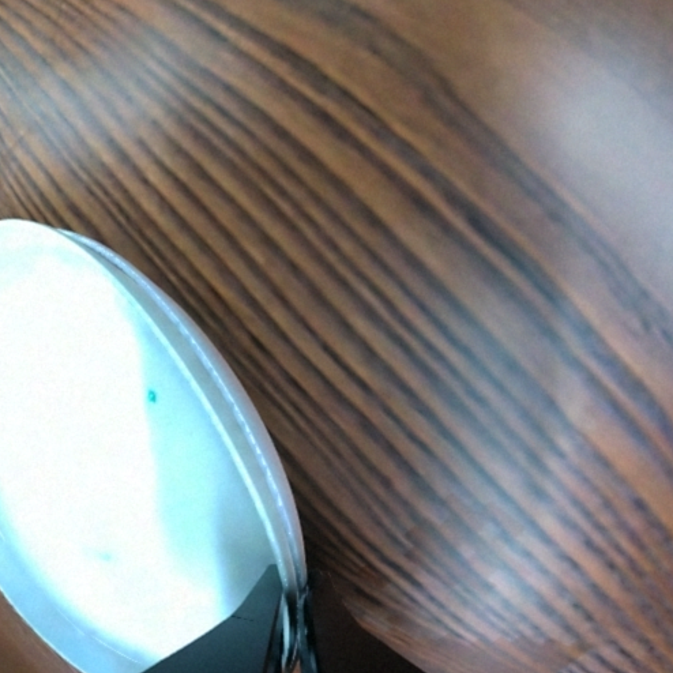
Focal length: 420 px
### The point at (94,102): lateral and vertical shift needed to align the TCP in millimetres?
left: 74, up: 140

### How much do the fingers need to go left or right to get in line with the point at (496,142) in millimetres?
right: 49

### How far should the end effector advance along its axis to be level with the point at (433,294) in millimetres? Just the number.
15

### What's the along-axis gap between the gripper tips and the point at (496,142) in millimetres? Just the number.
9

### how far left right up down to get on the point at (433,294)
Report lengths in millimetres.
right: 33, up: 72

